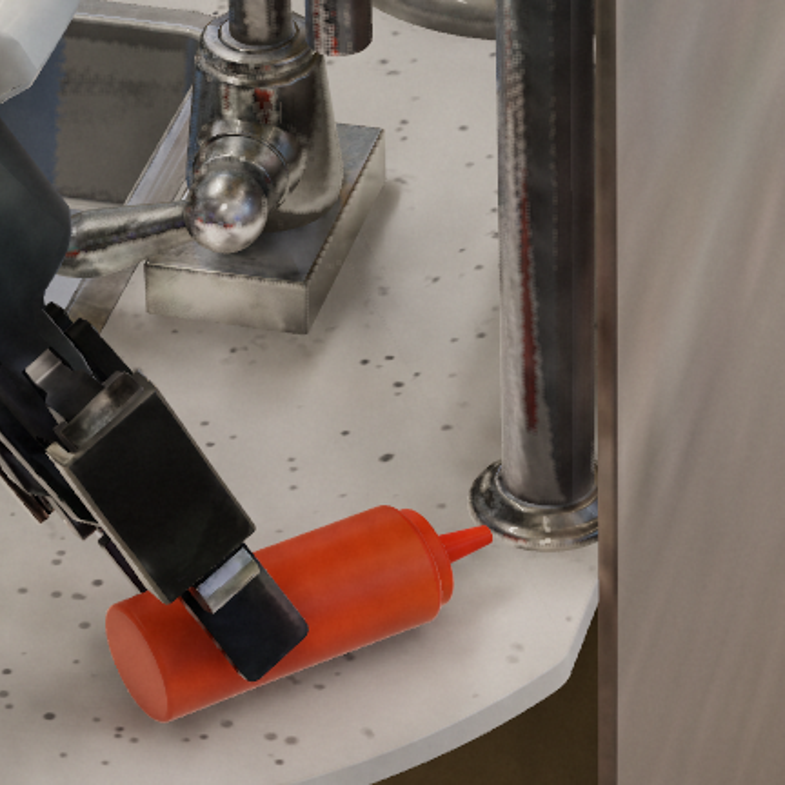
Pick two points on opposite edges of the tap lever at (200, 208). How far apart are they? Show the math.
Actual span ≈ 7.2 cm
Edge pixels: (69, 277), (283, 166)
Apparent span = √((283 − 69)² + (277 − 166)²) = 241 px
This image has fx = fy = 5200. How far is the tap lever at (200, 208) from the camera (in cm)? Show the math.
Depth = focal length × actual span ÷ apparent span = 5200 × 7.2 ÷ 241 = 155.4 cm
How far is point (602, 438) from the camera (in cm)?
141.4
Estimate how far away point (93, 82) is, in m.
1.708
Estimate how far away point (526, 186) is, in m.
1.397
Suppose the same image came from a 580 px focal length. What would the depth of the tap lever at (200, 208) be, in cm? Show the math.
Depth = focal length × actual span ÷ apparent span = 580 × 7.2 ÷ 241 = 17.3 cm
